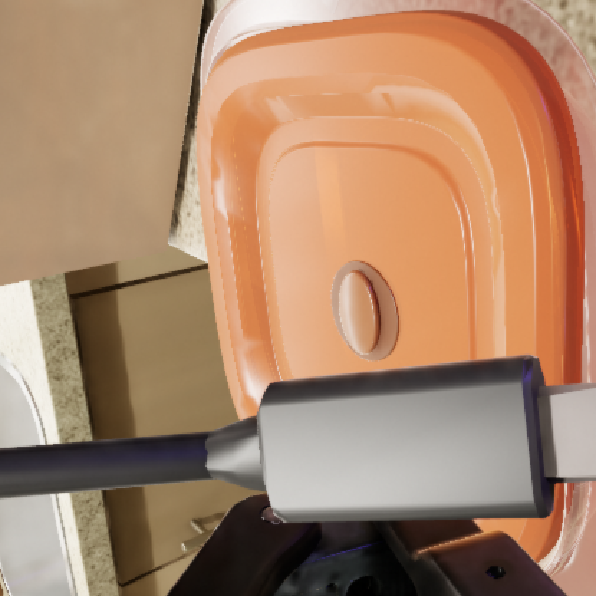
### In gripper terms, how much left/right and up/down until the tool tip points at pixel (84, 45)?
(A) left: 16.0 cm, then down: 7.2 cm (B) left: 16.0 cm, then up: 7.2 cm (C) right: 16.0 cm, then down: 7.2 cm (D) right: 16.0 cm, then up: 7.2 cm
(B) left: 16.0 cm, then up: 7.2 cm

### does pixel (92, 254) fall within 20 cm of gripper tips
(A) Yes (B) No
(B) No

### In the approach direction, what's the distance between the fingertips and pixel (84, 45)?
(A) 26.4 cm (B) 18.7 cm
(B) 18.7 cm

